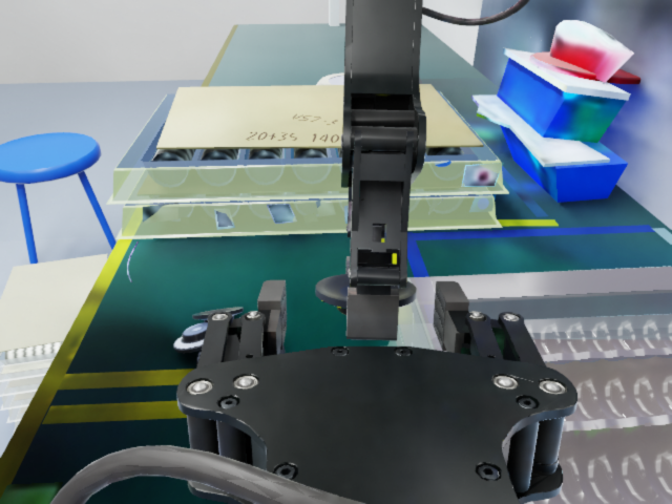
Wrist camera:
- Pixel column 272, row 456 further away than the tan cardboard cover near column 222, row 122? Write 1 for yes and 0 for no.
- 0
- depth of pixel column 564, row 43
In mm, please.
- about 651 millimeters
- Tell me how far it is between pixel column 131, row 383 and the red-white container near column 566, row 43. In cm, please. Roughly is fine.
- about 63 centimeters
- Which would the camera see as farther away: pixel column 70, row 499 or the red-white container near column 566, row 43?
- the red-white container near column 566, row 43
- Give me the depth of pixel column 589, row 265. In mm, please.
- about 506 millimeters
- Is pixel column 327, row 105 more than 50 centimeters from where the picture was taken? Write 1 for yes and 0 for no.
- 1
